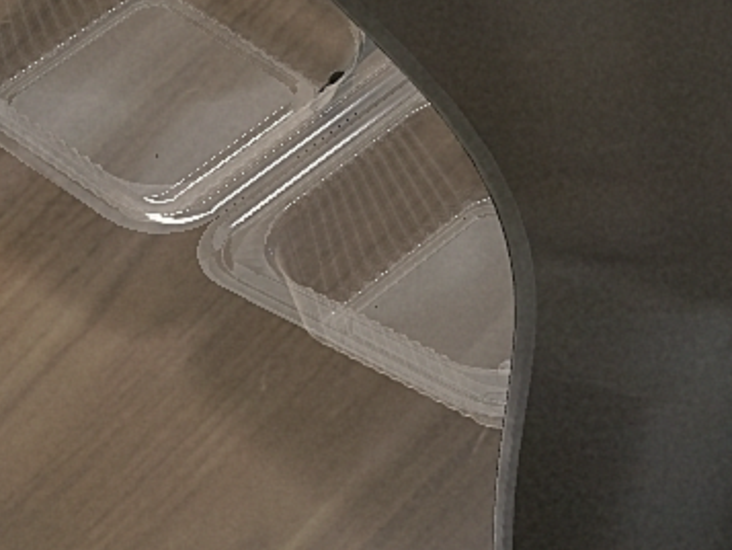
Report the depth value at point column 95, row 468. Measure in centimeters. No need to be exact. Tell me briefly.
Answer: The range from the camera to point column 95, row 468 is 121 centimeters.
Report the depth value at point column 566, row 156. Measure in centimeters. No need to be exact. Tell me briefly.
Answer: The range from the camera to point column 566, row 156 is 54 centimeters.
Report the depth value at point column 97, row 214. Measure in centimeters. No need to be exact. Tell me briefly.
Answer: The range from the camera to point column 97, row 214 is 129 centimeters.
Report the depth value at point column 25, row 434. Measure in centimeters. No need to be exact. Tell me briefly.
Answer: The range from the camera to point column 25, row 434 is 122 centimeters.
